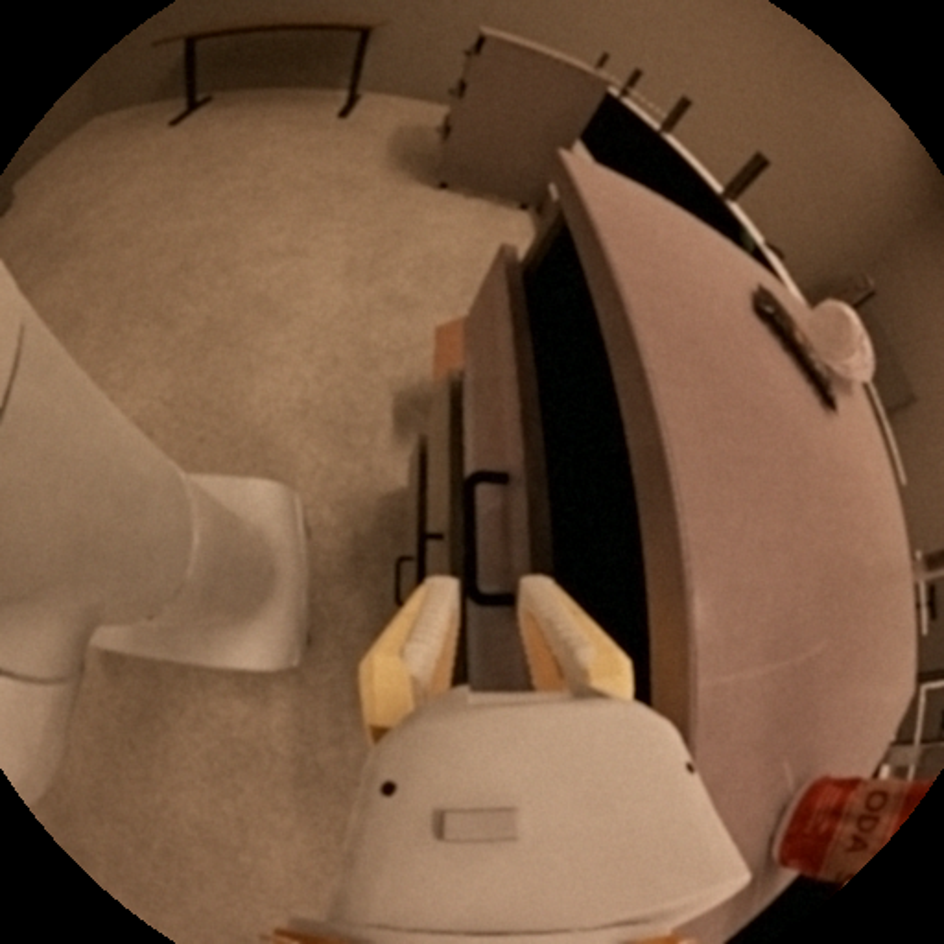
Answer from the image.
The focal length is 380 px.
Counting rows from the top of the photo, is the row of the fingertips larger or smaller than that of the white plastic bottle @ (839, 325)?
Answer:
Larger
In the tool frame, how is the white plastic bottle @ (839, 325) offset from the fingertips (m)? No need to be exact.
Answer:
0.36m right; 0.19m up; 0.09m forward
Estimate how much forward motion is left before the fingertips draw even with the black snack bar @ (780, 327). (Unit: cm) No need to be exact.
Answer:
8cm
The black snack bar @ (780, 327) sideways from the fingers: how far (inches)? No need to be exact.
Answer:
10in right
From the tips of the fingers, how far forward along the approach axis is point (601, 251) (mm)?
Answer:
37mm
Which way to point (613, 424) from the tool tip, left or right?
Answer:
Right
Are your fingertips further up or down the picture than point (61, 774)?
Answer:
Up
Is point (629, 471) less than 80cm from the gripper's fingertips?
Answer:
Yep
